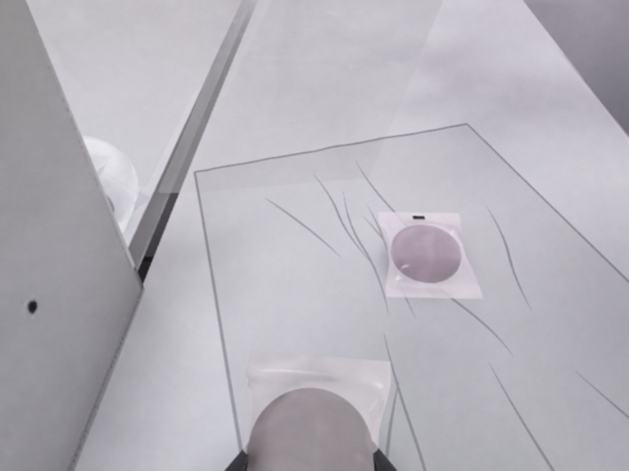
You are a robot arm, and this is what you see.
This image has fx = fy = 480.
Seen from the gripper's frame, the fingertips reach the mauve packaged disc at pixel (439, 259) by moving 3.1 inches right, 1.7 inches up and 5.1 inches forward.
